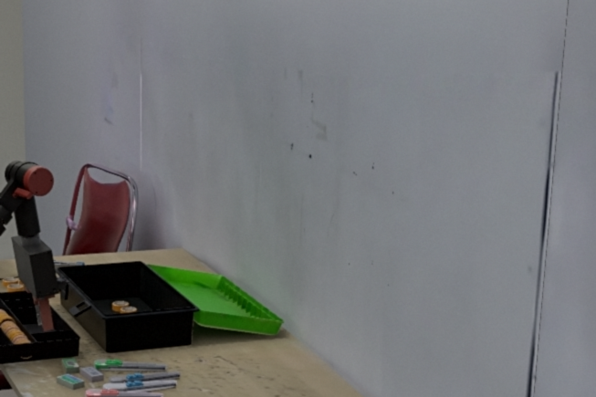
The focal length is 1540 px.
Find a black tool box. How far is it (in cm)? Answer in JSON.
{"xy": [96, 289], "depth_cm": 337.6}
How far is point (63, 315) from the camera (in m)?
3.28
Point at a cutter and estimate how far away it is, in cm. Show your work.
Location: (134, 395)
Edges: (85, 394), (163, 394)
Size in pixels = 163 − 85 = 78 px
Actual size ≈ 14.1 cm
Depth = focal length × actual size / size in pixels = 1540 × 14.1 / 78 = 278.4 cm
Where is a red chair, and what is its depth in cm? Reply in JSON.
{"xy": [99, 208], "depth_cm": 404.5}
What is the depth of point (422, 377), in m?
2.69
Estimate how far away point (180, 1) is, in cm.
367.7
